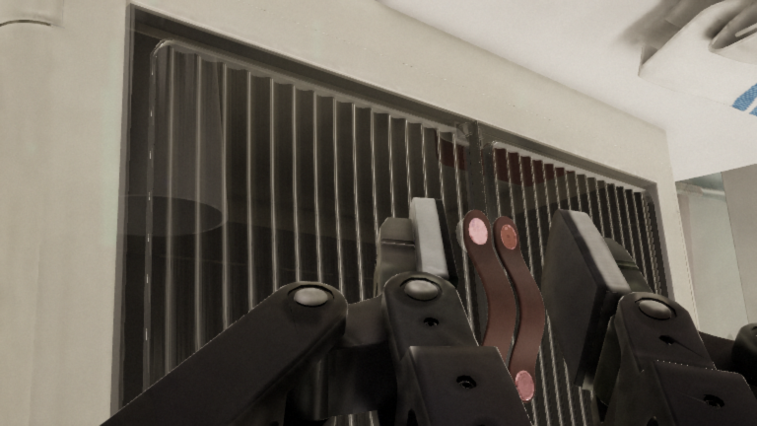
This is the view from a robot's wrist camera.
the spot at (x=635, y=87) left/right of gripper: right
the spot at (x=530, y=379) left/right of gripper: right
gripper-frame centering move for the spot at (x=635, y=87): right by 14.8 centimetres, down by 5.1 centimetres
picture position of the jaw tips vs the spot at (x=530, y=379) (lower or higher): higher
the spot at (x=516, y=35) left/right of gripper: right
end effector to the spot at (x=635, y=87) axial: 32.0 centimetres
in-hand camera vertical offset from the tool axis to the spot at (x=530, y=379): down by 15.3 centimetres
